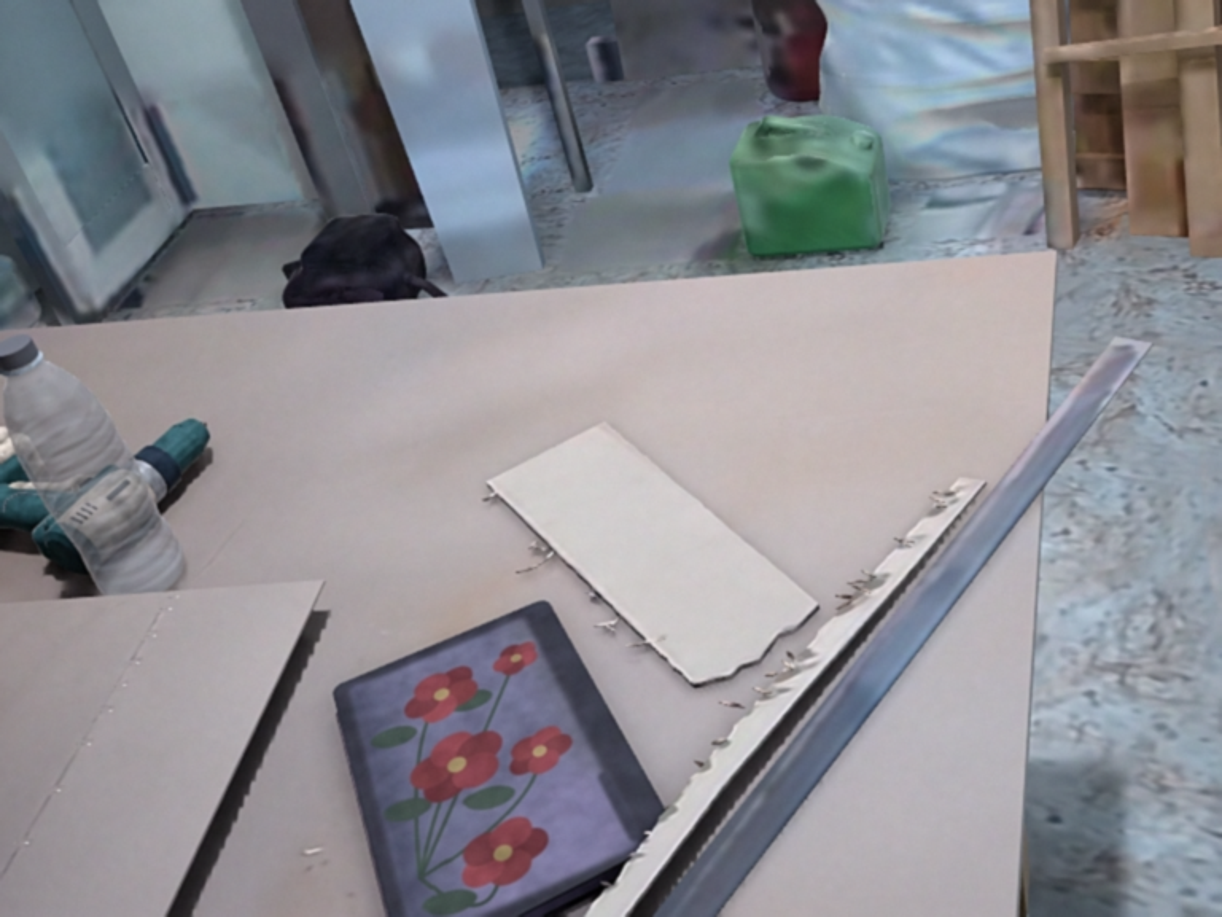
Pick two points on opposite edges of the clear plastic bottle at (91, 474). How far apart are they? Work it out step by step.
Physical size: about 7.4 cm
Endpoints: (44, 502), (131, 451)
Size in pixels = sqrt((131 - 44)^2 + (502 - 451)^2) = 101 px
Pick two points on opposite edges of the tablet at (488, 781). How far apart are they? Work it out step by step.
Physical size: about 16.9 cm
Endpoints: (364, 834), (620, 727)
Size in pixels = sqrt((620 - 364)^2 + (834 - 727)^2) = 277 px
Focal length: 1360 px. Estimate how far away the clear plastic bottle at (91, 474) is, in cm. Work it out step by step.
Depth = focal length * physical size / size in pixels = 1360 * 7.4 / 101 = 99.6 cm
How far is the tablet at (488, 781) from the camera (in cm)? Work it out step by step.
Depth = focal length * physical size / size in pixels = 1360 * 16.9 / 277 = 83.0 cm
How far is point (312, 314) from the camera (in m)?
1.453
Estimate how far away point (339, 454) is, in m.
1.214
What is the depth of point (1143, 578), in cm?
196.7
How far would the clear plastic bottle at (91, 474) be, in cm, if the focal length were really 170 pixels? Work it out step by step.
Depth = focal length * physical size / size in pixels = 170 * 7.4 / 101 = 12.5 cm
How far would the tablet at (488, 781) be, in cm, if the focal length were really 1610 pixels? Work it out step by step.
Depth = focal length * physical size / size in pixels = 1610 * 16.9 / 277 = 98.2 cm
